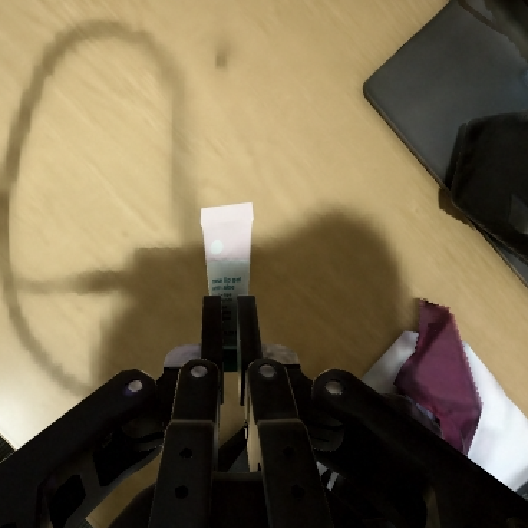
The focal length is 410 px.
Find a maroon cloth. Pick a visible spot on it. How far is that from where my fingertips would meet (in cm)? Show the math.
Where the fingertips would meet: at (229, 315), depth ~ 16.4 cm
Maroon cloth: at (446, 395), depth ~ 28.3 cm
Ahead = object depth - fingertip depth = 28.3 - 16.4 = 11.9 cm
Right of the fingertips ~ 15.4 cm
Down from the fingertips ~ 6.7 cm
Straight-line distance = sqrt(ahead**2 + right**2 + down**2) = sqrt(11.9**2 + 15.4**2 + 6.7**2) = 20.6 cm
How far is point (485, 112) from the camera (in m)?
0.352
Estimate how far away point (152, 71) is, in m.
0.290
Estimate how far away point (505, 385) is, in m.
0.328
